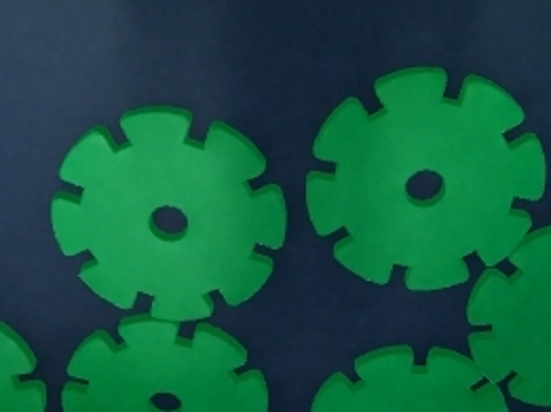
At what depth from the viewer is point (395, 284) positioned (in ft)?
0.400

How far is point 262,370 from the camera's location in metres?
0.130

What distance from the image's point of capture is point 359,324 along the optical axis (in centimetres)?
12.5

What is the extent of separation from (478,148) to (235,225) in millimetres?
35

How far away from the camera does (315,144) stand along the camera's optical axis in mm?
111

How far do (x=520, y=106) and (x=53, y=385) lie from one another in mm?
84

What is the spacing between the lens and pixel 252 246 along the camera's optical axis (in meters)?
0.117

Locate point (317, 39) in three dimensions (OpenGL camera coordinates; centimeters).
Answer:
(0.6, 2.1, -10.7)

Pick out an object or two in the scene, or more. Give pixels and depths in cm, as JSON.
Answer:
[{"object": "green snowflake block", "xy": [119, 273], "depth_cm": 12.0}]

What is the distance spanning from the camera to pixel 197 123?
112 mm

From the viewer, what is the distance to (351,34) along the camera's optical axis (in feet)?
0.348

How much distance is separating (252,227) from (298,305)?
0.016 metres

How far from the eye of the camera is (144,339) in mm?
125

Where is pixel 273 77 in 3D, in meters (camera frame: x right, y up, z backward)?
(0.000, 0.017, -0.109)
